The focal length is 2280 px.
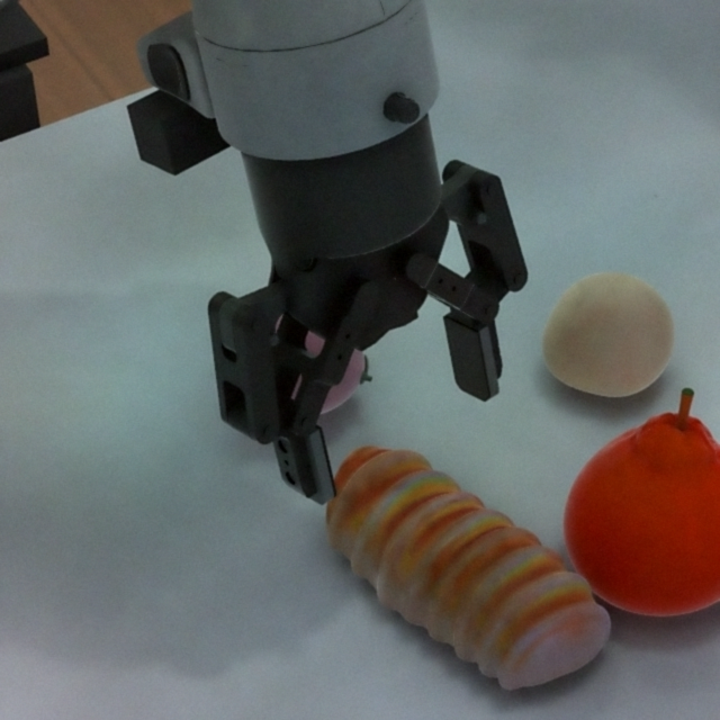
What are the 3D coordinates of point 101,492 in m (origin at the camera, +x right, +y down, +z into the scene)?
(-0.119, 0.061, 1.048)

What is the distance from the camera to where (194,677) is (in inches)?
38.15

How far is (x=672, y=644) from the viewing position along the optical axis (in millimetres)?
976

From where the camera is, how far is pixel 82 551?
1.022 m

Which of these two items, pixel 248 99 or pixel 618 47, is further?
pixel 618 47

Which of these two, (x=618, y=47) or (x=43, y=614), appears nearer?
(x=43, y=614)

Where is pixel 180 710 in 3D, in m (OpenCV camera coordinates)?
(-0.075, 0.147, 0.957)

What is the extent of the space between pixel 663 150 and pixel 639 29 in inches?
4.30

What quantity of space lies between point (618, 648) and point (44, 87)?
1.640 metres

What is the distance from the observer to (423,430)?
3.516 ft

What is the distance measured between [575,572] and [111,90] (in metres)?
1.572

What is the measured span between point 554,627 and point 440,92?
16.25 inches

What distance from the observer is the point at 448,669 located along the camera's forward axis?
969 mm

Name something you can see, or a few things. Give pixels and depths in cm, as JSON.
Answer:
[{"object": "orange ridged bread", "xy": [518, 632], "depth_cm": 93.9}]

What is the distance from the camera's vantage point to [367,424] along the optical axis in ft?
3.527

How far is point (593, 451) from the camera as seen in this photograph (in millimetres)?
1059

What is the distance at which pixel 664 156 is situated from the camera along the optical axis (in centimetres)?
121.4

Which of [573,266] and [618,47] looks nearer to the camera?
[573,266]
